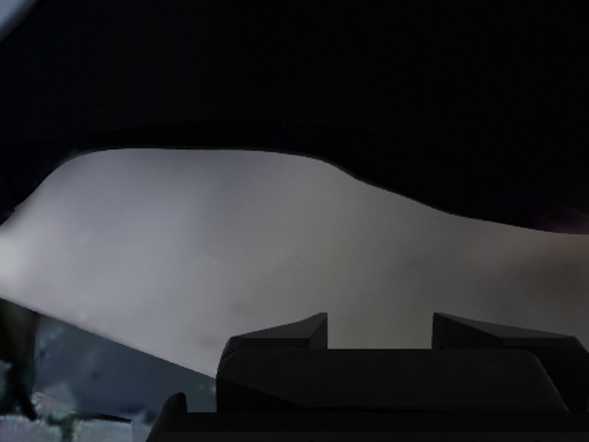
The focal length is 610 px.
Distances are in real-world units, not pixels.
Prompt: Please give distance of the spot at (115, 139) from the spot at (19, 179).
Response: Approximately 51 millimeters.

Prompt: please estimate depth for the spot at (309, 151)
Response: Its depth is about 287 millimeters.

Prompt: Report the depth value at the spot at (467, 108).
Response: Somewhere near 270 millimeters.

